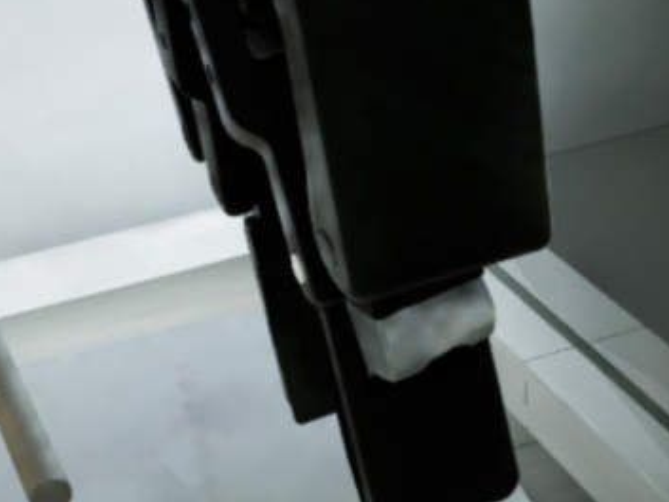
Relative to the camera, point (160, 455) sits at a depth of 1.7 metres.
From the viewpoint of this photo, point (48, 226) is 2.0 metres away.
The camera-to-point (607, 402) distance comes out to 1.6 metres.
